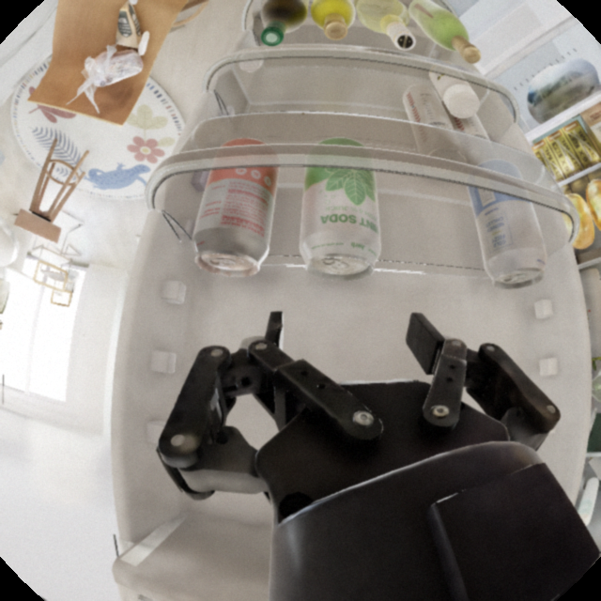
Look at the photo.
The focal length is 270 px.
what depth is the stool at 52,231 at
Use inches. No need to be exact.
46 in.
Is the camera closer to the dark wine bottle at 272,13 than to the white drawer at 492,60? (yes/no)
Yes.
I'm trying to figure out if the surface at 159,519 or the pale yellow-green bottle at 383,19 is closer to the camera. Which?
The surface at 159,519.
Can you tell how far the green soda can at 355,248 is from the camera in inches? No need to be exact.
7 in.
